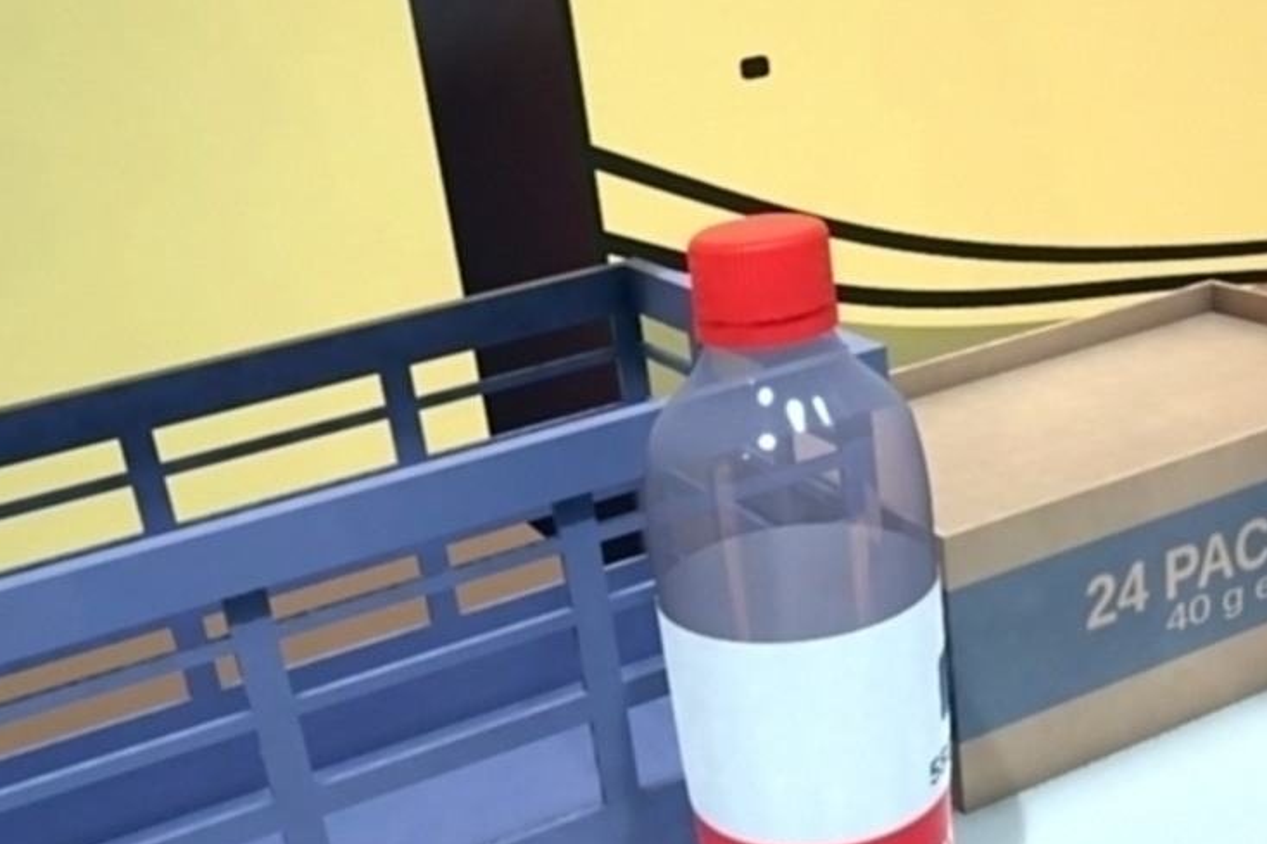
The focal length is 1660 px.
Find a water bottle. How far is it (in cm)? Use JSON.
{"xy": [829, 732], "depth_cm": 35.2}
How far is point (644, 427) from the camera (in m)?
0.41
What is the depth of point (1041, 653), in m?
0.49
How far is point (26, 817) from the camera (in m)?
0.52
